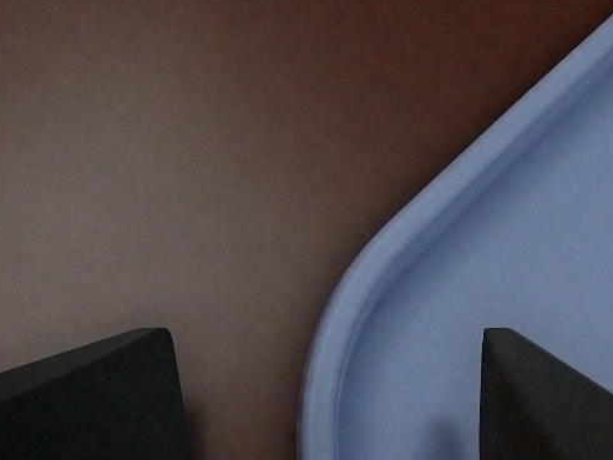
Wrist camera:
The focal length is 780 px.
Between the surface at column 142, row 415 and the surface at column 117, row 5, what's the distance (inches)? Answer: 2.5 inches.
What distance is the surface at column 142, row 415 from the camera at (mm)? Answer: 69 millimetres.
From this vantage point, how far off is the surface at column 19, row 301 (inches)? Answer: 3.9 inches.
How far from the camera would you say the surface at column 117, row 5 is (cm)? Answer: 11.1 centimetres.
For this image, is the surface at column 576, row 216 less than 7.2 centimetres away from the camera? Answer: No.
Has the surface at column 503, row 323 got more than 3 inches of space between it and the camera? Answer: Yes.
